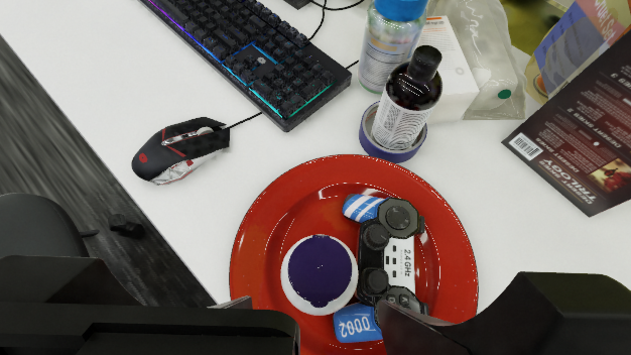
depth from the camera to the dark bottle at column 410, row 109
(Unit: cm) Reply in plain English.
Estimated at 27.3 centimetres.
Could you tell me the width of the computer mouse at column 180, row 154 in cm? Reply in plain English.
Roughly 6.3 centimetres.
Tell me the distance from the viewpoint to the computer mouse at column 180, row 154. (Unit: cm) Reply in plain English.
Its depth is about 31.6 centimetres.
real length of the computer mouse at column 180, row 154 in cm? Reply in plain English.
Roughly 11.8 centimetres.
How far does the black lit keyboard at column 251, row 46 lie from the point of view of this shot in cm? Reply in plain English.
I'd estimate 40.3 centimetres.
